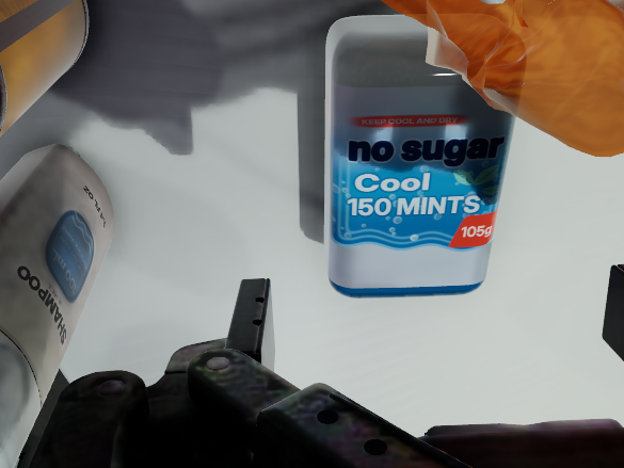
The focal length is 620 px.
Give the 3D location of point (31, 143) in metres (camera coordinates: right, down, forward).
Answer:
(-0.105, -0.034, 0.229)

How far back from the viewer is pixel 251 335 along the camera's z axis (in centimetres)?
12.4

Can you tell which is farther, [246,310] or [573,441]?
[246,310]

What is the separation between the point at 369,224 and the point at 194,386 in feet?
0.363

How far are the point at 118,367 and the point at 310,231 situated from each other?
116mm

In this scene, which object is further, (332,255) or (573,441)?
(332,255)

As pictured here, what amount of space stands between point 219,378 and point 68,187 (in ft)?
0.443

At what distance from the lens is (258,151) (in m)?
0.235

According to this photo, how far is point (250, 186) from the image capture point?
24.2 cm

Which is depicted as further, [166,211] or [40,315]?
[166,211]

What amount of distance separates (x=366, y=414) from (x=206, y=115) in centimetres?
16.3

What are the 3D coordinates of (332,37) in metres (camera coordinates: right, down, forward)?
(0.006, -0.061, 0.192)

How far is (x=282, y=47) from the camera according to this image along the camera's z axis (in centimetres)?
21.5

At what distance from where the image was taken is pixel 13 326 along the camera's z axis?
0.517 feet

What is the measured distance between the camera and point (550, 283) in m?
0.274

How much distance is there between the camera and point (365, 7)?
0.688ft

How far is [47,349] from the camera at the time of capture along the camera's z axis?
0.170m
